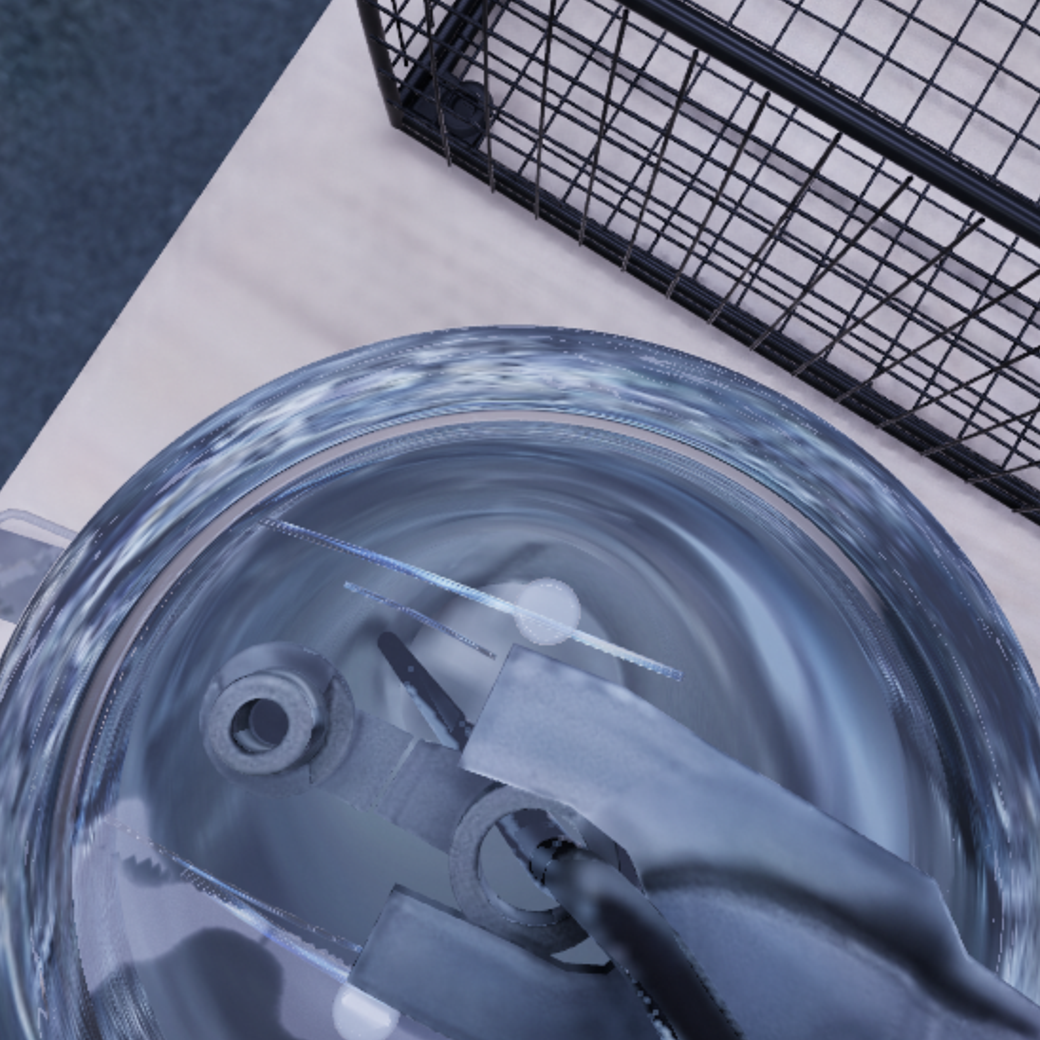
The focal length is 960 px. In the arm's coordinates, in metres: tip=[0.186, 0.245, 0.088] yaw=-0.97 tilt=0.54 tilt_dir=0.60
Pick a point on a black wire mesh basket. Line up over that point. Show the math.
Black wire mesh basket: at (469, 109)
Going straight down, the gripper lands at: (500, 718)
Offset right in the image ≈ -0.003 m
Offset up in the image ≈ 0.153 m
Image right, in the arm's axes = (cos(yaw), sin(yaw)) = (cos(-0.97), sin(-0.97)) = (0.565, -0.825)
Image up, in the arm's axes = (-sin(yaw), cos(yaw)) = (0.825, 0.565)
Move = offset right · image right + offset up · image up = -0.003 · (0.565, -0.825) + 0.153 · (0.825, 0.565) = (0.125, 0.089) m
Target = tip + move = (0.186, 0.245) + (0.125, 0.089) = (0.311, 0.334) m
Length of the move = √(0.125² + 0.089²) = 0.153 m
Lined up already (within 0.02 m)? 0.153 ≥ 0.02, so no
